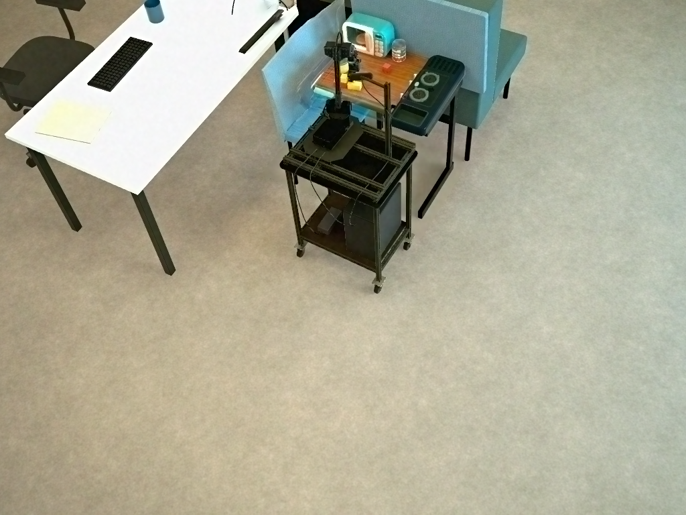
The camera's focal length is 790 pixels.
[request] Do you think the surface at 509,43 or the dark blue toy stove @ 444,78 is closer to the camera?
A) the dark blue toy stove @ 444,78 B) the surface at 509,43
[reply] A
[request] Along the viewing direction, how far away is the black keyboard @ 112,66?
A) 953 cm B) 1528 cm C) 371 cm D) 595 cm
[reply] C
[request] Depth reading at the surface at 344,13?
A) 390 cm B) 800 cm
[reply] A
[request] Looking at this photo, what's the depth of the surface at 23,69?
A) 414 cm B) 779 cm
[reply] A
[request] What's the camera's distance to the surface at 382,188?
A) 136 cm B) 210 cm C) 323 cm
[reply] C
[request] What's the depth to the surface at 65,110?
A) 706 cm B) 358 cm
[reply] B
